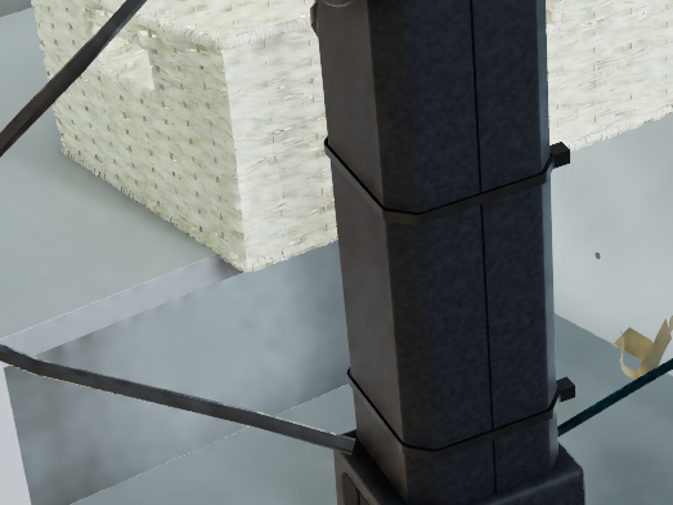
Q: Please estimate how far the point at <368, 206> lies from the gift bag at <644, 348>. Report lengths in m.
A: approx. 1.19 m
Q: Tell me the distance from the camera to the gift bag at <644, 348>. Report lengths in m.
A: approx. 1.80 m
Q: How far off is the point at <357, 286> from whoever took this picture? Report lengths in m.
A: approx. 0.67 m
Q: What's the range from the camera to the point at <41, 294>? Report lengths in m.
A: approx. 1.28 m
Q: Please determine how far apart the point at <412, 393> and the point at <357, 286> are. Report lengths in m.
A: approx. 0.04 m
Q: In this image, is the point at <412, 393> over 0.36 m away from the camera?
A: yes
Q: how much behind the point at <368, 206> is the point at <604, 223>
Report lengths in m.
A: approx. 1.35 m
Q: What's the as-the-crow-flies distance from the point at <264, 278> to the point at <632, 403>? Report lengths in m.
A: approx. 0.34 m
